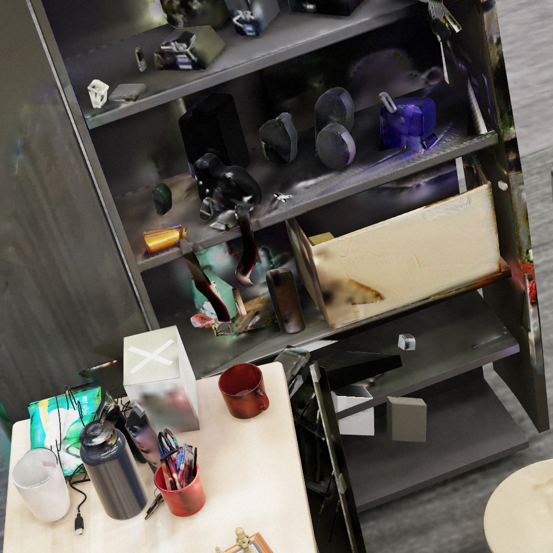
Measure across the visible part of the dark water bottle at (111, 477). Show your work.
Physical span ≈ 9.0 cm
Edge pixels: (93, 486), (137, 467)
Apparent span = √((137 - 93)² + (486 - 467)²) = 48 px
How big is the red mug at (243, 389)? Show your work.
Physical span ≈ 11.5 cm
Edge pixels: (235, 364), (252, 417)
Apparent span = √((252 - 235)² + (417 - 364)²) = 56 px
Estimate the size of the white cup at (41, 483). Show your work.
Physical span ≈ 14.4 cm
Edge pixels: (25, 453), (61, 517)
Apparent span = √((61 - 25)² + (517 - 453)²) = 73 px
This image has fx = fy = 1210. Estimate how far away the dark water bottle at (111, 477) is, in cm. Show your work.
Distance = focal length × physical span / apparent span = 1210 × 9.0 / 48 = 226.9 cm
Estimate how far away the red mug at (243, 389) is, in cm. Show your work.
Distance = focal length × physical span / apparent span = 1210 × 11.5 / 56 = 248.5 cm
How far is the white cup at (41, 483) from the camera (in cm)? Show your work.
Distance = focal length × physical span / apparent span = 1210 × 14.4 / 73 = 238.7 cm
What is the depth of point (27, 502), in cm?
233.9
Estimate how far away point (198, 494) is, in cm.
229.2
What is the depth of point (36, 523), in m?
2.387
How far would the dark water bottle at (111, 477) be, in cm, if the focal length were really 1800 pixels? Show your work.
Distance = focal length × physical span / apparent span = 1800 × 9.0 / 48 = 337.5 cm
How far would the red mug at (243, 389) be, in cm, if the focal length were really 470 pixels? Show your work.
Distance = focal length × physical span / apparent span = 470 × 11.5 / 56 = 96.5 cm
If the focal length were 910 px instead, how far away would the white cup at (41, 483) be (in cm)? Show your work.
Distance = focal length × physical span / apparent span = 910 × 14.4 / 73 = 179.5 cm
